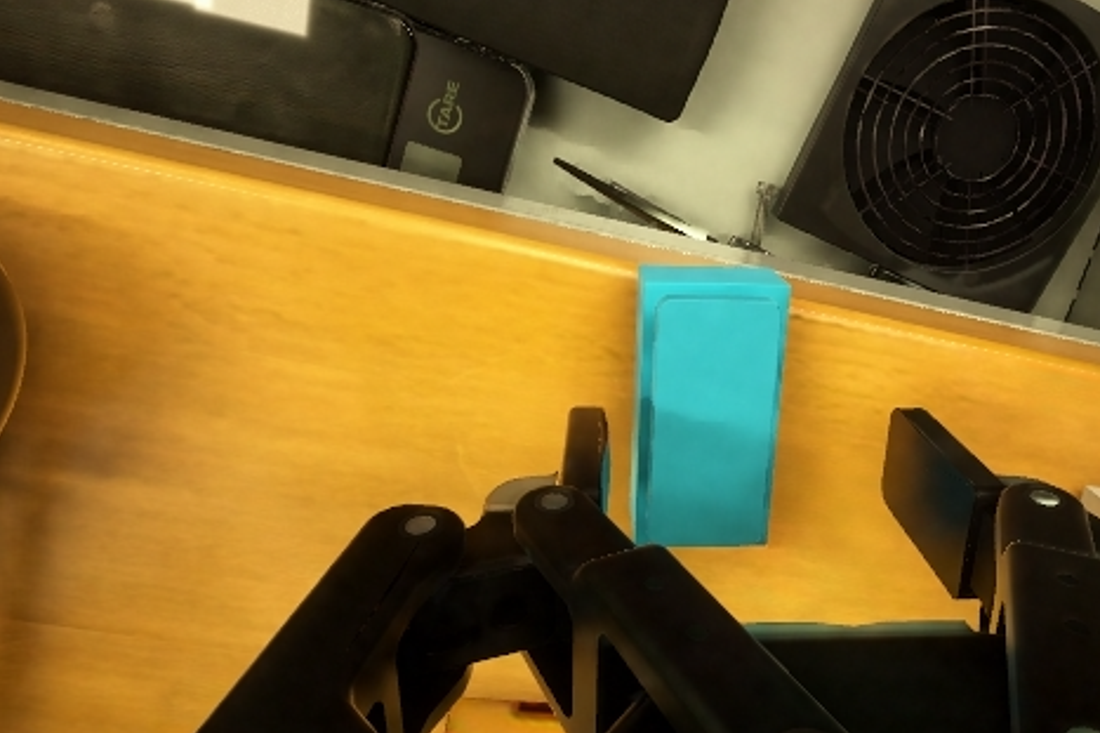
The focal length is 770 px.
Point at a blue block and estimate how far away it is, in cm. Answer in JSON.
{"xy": [710, 498], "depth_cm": 17.5}
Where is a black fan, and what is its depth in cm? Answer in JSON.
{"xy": [985, 166], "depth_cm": 32.5}
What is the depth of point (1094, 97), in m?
0.32
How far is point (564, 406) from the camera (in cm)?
19.1
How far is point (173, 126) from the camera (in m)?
0.22
